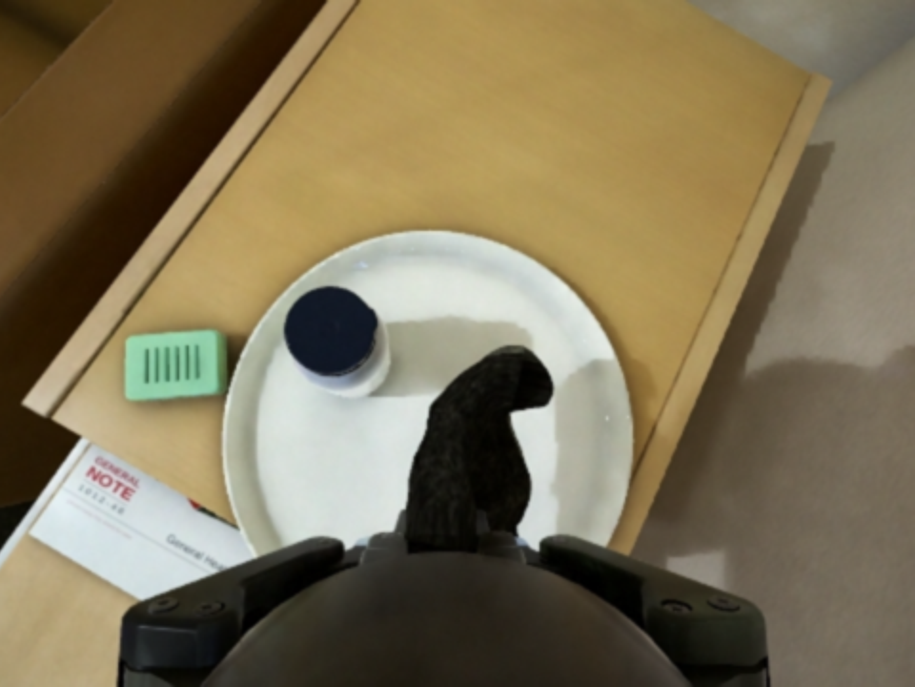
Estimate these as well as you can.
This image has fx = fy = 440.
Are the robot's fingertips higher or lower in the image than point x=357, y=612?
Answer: In the image, the robot's fingertips appear higher than point x=357, y=612.
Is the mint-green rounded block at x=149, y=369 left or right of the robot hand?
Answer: Should be left.
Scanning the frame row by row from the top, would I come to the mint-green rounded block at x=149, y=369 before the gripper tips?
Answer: Yes.
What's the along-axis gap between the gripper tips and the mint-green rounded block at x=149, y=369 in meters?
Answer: Around 0.086 m forward.
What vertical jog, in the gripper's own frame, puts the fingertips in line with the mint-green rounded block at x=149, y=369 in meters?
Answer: Around 0.074 m up, I think.
